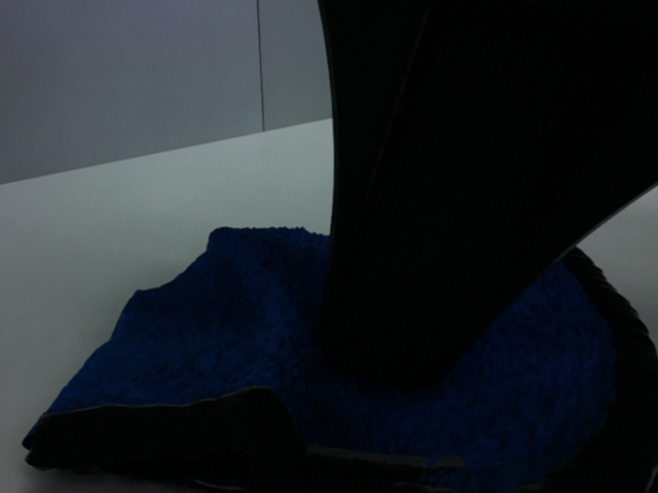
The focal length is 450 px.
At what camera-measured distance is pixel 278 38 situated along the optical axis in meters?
0.508

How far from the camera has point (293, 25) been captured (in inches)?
20.79

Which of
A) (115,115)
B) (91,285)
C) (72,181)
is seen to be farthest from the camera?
(115,115)

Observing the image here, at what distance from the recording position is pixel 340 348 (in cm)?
8.5

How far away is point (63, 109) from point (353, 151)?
32.5 cm

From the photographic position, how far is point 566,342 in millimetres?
91

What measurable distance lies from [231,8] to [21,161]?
249mm

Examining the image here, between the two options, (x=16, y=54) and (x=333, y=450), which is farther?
(x=16, y=54)

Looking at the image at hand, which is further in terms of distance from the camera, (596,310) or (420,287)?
(596,310)

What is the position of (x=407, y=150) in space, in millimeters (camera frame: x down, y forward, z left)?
(-14, 68, -12)

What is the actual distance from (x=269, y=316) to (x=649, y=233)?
180mm

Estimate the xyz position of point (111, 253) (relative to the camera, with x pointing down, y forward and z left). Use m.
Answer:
(0.003, 0.172, 0.083)

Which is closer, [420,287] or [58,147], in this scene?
[420,287]

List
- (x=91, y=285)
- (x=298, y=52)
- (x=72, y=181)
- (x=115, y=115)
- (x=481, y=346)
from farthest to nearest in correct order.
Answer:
(x=298, y=52)
(x=115, y=115)
(x=72, y=181)
(x=91, y=285)
(x=481, y=346)

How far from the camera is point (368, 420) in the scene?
0.266ft

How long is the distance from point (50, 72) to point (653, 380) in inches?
14.11

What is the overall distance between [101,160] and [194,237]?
20.7 centimetres

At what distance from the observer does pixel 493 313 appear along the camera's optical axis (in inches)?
2.84

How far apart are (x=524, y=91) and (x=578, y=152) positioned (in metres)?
0.012

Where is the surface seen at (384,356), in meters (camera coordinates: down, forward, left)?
(0.020, 0.083, -0.010)

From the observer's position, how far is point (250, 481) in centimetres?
7.1

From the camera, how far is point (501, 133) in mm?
64

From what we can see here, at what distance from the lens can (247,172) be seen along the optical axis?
303 mm
